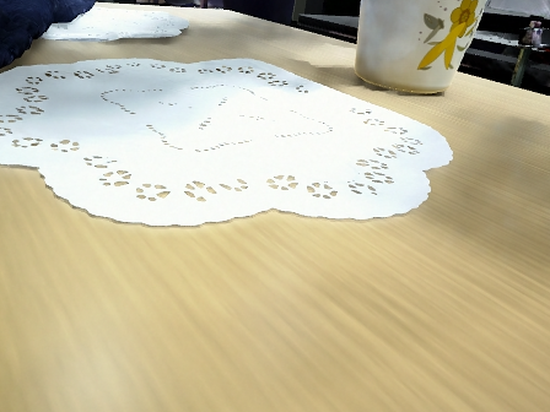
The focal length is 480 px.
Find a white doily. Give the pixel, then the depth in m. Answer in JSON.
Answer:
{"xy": [92, 16], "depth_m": 0.533}

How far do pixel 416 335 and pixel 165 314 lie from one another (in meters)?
0.060

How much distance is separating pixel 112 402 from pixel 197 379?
17mm

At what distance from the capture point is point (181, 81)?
310mm

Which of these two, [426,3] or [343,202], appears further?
[426,3]

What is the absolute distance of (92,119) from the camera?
0.225 metres

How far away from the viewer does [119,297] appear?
0.378ft

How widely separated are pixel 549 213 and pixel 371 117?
12.1 centimetres

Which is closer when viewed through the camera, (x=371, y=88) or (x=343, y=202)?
(x=343, y=202)

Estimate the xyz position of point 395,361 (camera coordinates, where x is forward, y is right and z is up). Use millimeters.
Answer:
(110, 27, -35)

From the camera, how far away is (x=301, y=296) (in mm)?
126

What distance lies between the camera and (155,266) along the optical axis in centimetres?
12.9

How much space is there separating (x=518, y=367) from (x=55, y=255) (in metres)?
0.117

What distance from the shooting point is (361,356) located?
11.0 cm

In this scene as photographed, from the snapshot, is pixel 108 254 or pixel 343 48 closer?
pixel 108 254

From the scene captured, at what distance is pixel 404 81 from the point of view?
0.365 meters

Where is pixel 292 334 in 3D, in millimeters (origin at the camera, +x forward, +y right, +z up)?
(113, 4, -30)

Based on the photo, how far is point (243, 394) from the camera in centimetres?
9.5
